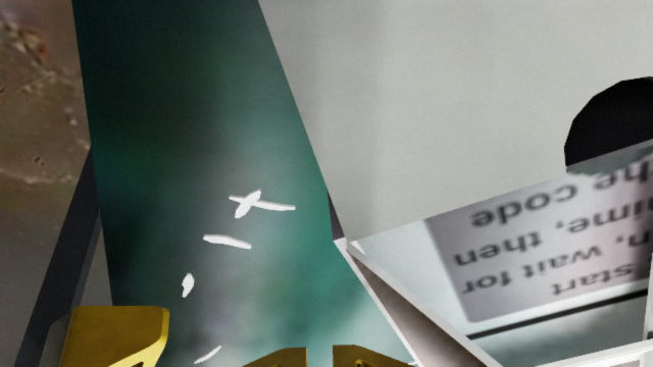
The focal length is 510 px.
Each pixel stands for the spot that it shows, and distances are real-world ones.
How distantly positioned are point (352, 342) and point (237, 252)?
11.4cm

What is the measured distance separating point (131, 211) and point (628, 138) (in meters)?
0.188

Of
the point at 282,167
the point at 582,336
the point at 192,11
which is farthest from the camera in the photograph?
the point at 282,167

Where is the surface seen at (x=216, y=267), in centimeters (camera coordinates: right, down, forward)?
(-5.2, 4.0, 24.4)

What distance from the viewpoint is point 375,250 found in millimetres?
89

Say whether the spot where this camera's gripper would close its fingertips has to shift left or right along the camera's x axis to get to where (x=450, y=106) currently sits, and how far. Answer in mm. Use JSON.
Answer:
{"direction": "right", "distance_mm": 18}

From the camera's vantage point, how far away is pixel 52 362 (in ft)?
0.589

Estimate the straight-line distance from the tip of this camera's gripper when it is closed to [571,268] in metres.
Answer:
0.051

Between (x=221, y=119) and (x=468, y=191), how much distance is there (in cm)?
12.6

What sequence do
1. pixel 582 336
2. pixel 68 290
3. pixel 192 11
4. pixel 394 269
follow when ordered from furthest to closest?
pixel 68 290 > pixel 192 11 > pixel 582 336 > pixel 394 269

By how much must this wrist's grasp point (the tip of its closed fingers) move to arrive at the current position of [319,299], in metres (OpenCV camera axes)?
(-0.003, 0.030, 0.181)

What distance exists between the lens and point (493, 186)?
7.0cm

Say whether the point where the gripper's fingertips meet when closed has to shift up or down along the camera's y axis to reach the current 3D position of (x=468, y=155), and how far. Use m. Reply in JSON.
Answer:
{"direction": "up", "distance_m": 0.036}

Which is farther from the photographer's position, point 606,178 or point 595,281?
point 595,281

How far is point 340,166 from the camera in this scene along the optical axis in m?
0.073

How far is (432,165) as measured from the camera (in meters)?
0.071

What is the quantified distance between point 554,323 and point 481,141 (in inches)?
2.58

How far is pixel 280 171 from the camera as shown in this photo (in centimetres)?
20.2

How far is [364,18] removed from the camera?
0.069 m

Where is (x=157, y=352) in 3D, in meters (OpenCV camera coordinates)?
(-0.055, 0.055, 0.167)

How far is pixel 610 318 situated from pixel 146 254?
187mm

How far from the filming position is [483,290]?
101 millimetres

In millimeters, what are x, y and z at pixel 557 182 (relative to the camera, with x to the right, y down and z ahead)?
(36, 0, 80)

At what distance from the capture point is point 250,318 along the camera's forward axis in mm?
281

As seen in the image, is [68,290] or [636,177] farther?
[68,290]

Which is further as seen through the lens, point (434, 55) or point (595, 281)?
point (595, 281)

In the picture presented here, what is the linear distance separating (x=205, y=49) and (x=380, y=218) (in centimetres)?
10.9
